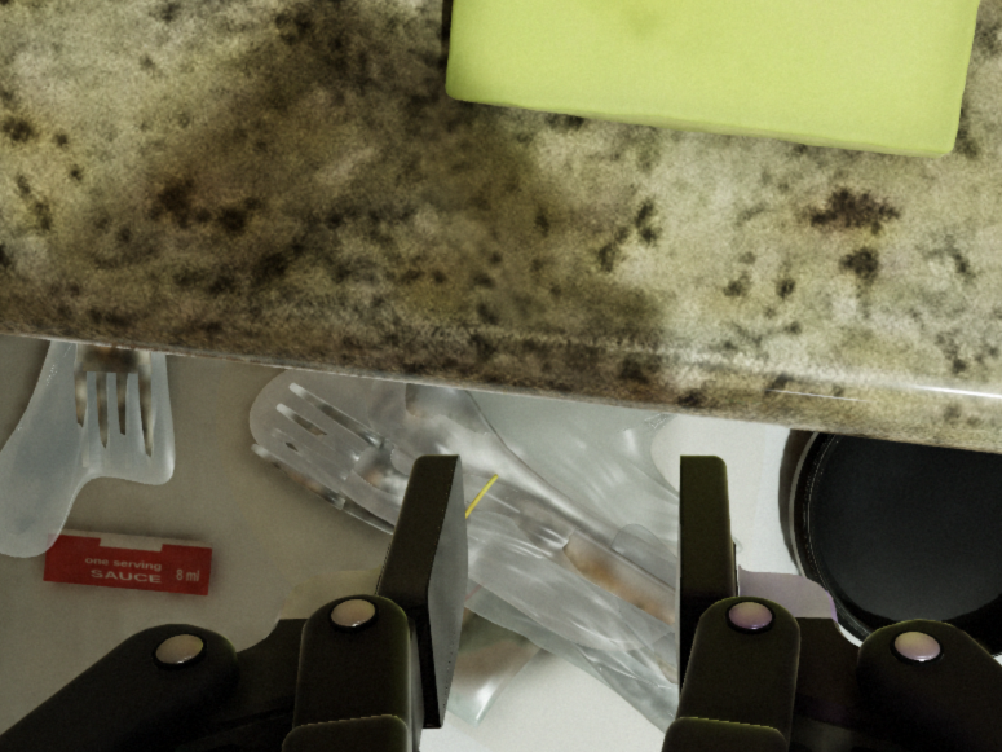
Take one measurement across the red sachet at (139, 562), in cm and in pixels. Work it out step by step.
Physical size ≈ 5.6 cm
Opposite edges: (45, 554), (210, 569)
Size in the image = √((210 - 45)² + (569 - 554)²) = 166 px
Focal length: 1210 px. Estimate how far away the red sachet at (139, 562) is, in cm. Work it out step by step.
Distance from the camera = focal length · physical size / size in the image = 1210 · 5.6 / 166 = 40.8 cm
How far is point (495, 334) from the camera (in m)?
0.287
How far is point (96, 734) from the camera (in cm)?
12.2
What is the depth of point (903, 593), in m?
0.404
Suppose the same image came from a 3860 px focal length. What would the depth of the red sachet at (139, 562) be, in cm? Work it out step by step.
Distance from the camera = focal length · physical size / size in the image = 3860 · 5.6 / 166 = 130.2 cm
